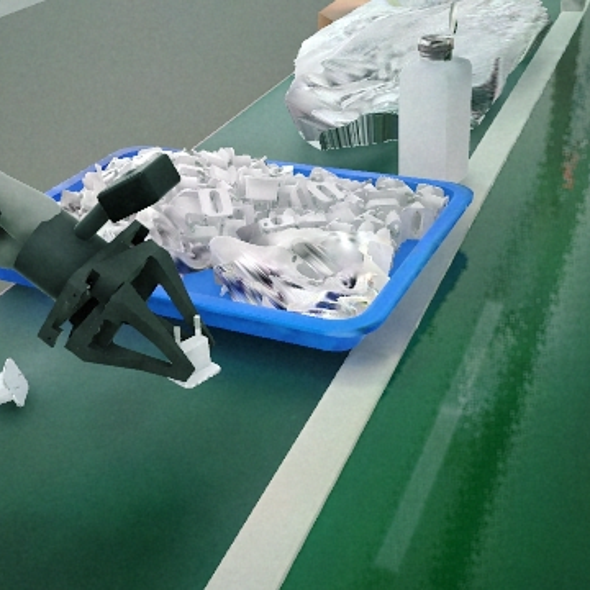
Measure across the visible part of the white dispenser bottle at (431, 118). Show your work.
Actual size ~ 8.3 cm
Opposite edges: (398, 117), (469, 120)
Size in pixels = sqrt((469 - 398)**2 + (120 - 117)**2) = 71 px
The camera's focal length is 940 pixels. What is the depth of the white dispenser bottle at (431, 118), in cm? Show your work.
Depth = focal length * actual size / size in pixels = 940 * 8.3 / 71 = 109.9 cm
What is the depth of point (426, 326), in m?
0.820
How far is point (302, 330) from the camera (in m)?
0.757
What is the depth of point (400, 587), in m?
0.559
